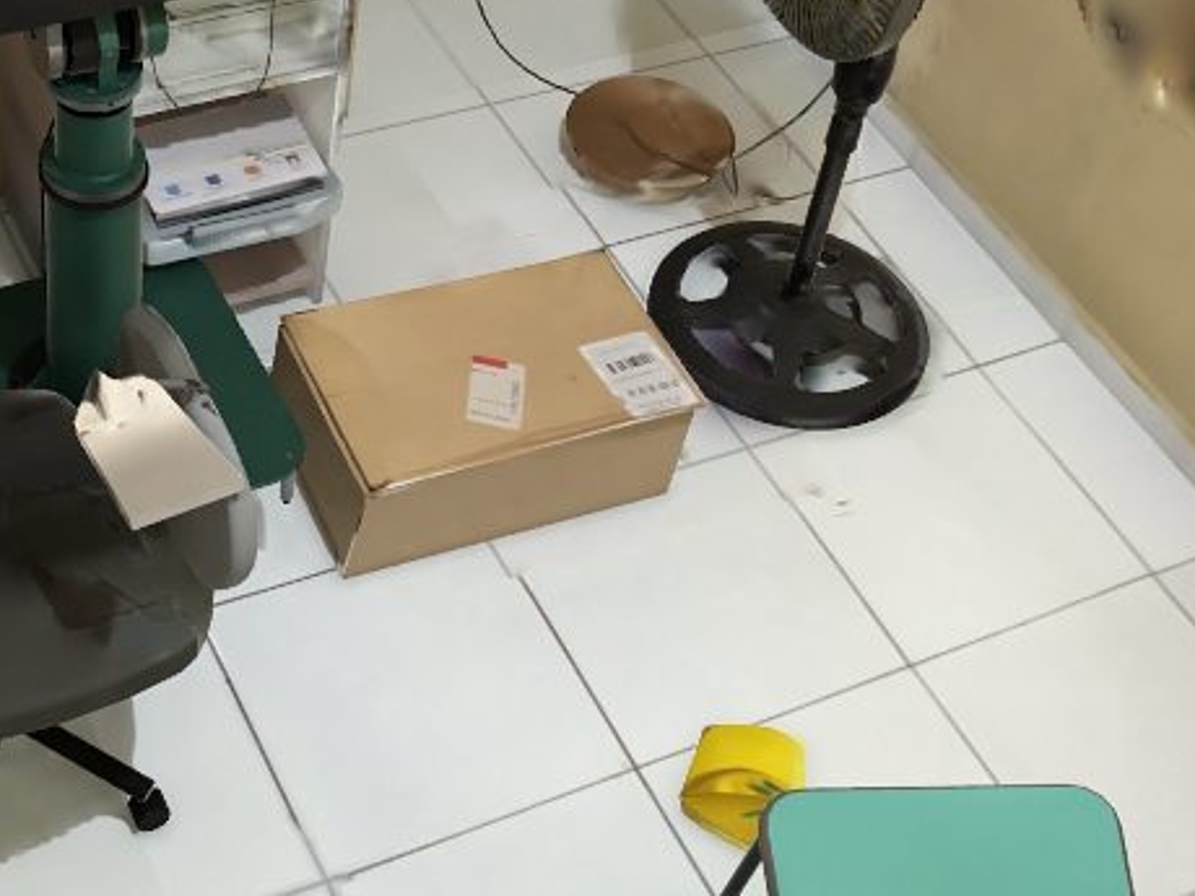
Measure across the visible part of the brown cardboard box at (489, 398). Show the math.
Actual size ≈ 40.7 cm
Edges: (460, 280), (523, 532)
Size in the image = √((523 - 460)² + (532 - 280)²) = 260 px
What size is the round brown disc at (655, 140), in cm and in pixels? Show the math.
Actual size ≈ 30.8 cm
Edges: (569, 140), (735, 140)
Size in the image = 735 - 569 = 166 px
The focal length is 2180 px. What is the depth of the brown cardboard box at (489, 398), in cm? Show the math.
Depth = focal length × actual size / size in the image = 2180 × 40.7 / 260 = 341.3 cm
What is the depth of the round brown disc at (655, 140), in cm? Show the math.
Depth = focal length × actual size / size in the image = 2180 × 30.8 / 166 = 404.5 cm
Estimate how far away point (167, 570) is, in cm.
272.3
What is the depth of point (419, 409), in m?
3.259
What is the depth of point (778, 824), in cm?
249.9
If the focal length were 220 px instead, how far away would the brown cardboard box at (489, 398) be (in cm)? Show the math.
Depth = focal length × actual size / size in the image = 220 × 40.7 / 260 = 34.4 cm
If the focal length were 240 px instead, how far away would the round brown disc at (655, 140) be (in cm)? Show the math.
Depth = focal length × actual size / size in the image = 240 × 30.8 / 166 = 44.5 cm
